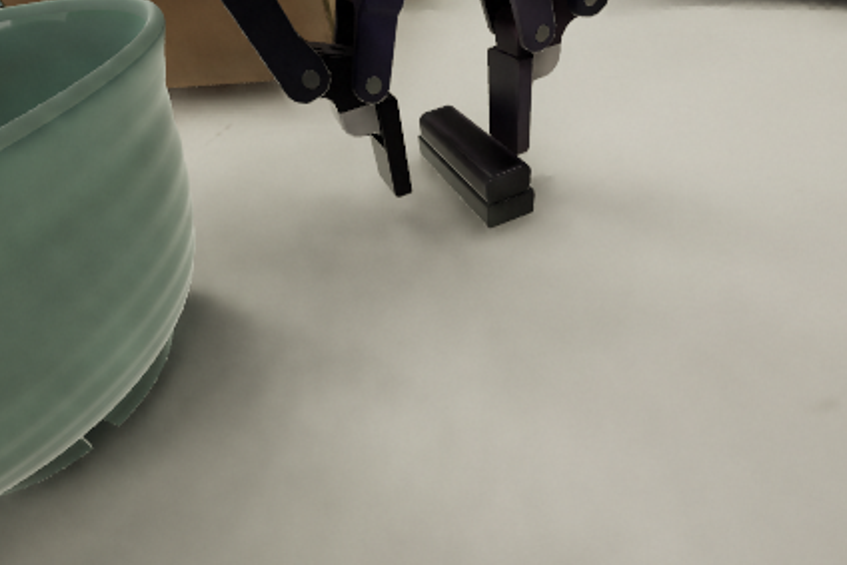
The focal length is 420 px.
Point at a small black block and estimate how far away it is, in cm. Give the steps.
Position in the image: (452, 156)
Endpoints: (451, 188), (498, 141)
Size in the image = sqrt((498 - 451)^2 + (188 - 141)^2) = 66 px
Physical size: about 2.7 cm
Distance from the camera = focal length * physical size / size in the image = 420 * 2.7 / 66 = 17.2 cm
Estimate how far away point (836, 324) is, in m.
0.115
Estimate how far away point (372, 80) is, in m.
0.127
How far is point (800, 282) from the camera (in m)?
0.126
